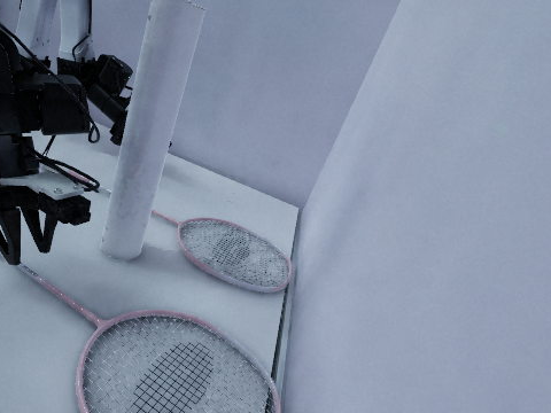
sensor-to-badminton racket at x=79, y=382 distance: 35 cm
distant one of the point at x=179, y=6, the point at x=258, y=339: The point at x=258, y=339
distance from the badminton racket at x=79, y=382 to the white shuttlecock tube at x=136, y=185: 26 cm
the white shuttlecock tube at x=136, y=185 observed depth: 50 cm
the point at x=411, y=107 depth estimate: 43 cm
depth at the point at x=331, y=98: 93 cm
the point at x=26, y=174 depth (from camera): 41 cm
